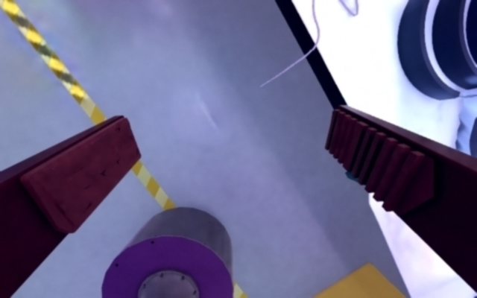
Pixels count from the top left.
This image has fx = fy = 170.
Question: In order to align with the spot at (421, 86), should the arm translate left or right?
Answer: Right.

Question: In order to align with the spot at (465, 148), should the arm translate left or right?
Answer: Right.

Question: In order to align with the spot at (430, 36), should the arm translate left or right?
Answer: Right.

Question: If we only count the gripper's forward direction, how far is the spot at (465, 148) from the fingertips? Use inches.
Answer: 5.3 in more.

